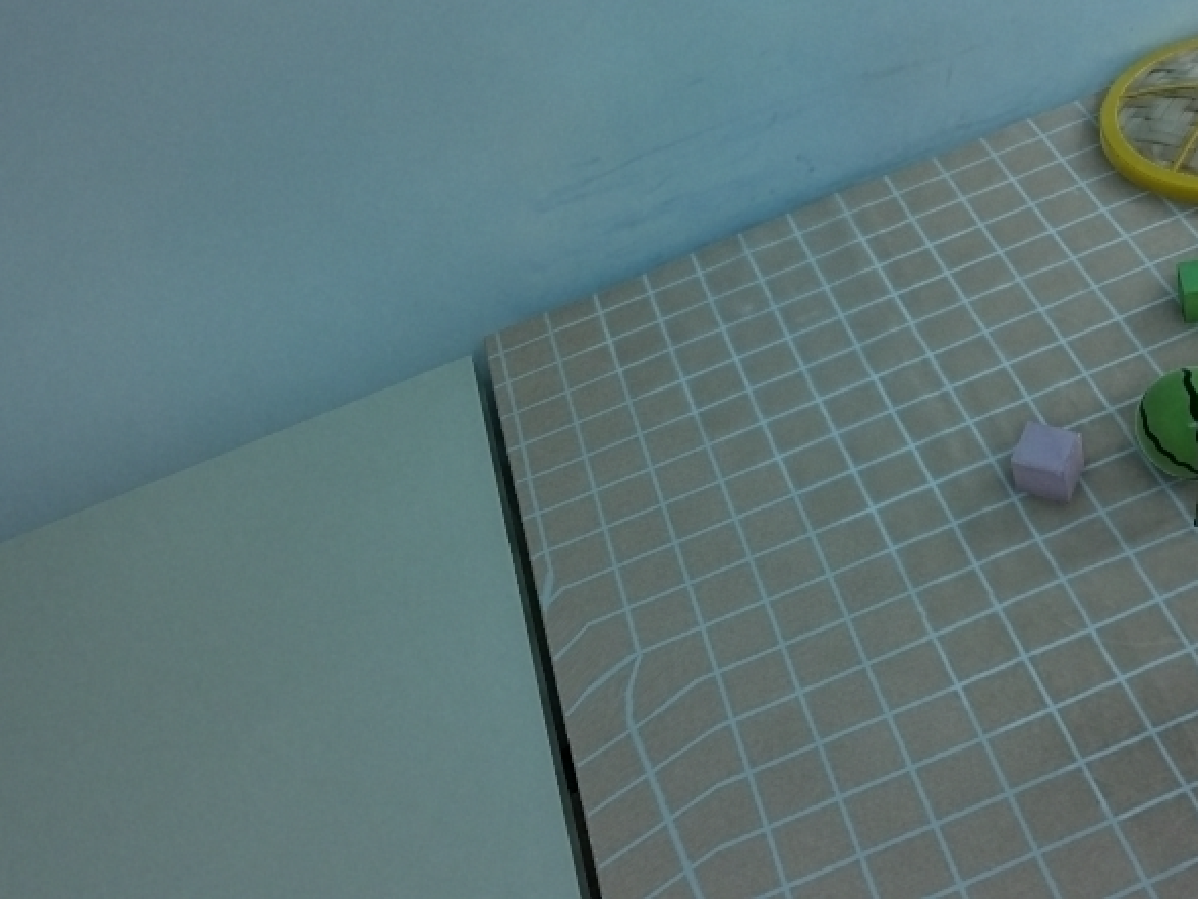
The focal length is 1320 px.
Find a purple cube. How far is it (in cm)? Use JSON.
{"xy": [1038, 466], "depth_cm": 90.4}
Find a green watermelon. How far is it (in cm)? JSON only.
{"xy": [1186, 417], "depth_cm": 86.3}
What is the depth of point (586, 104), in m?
1.082
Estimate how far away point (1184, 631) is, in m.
0.836
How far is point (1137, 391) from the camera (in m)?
0.976
